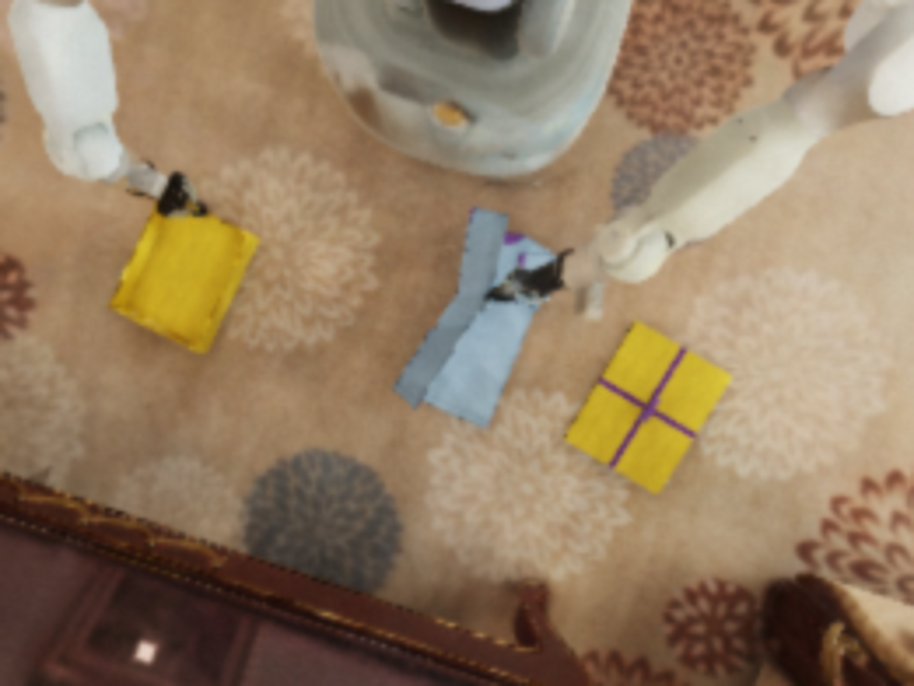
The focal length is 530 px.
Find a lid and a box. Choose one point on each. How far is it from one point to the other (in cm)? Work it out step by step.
Lid: at (660, 390), depth ≈ 113.4 cm
Box: at (201, 285), depth ≈ 119.7 cm
Offset in the image plane ≈ 104.2 cm
Depth offset = 119.7 - 113.4 = 6.3 cm
Straight-line distance = √(offset in the image plane² + depth offset²) = √(104.2² + 6.3²) = 104.4 cm
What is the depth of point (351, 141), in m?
1.17
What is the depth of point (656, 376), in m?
1.13
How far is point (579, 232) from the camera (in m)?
1.15
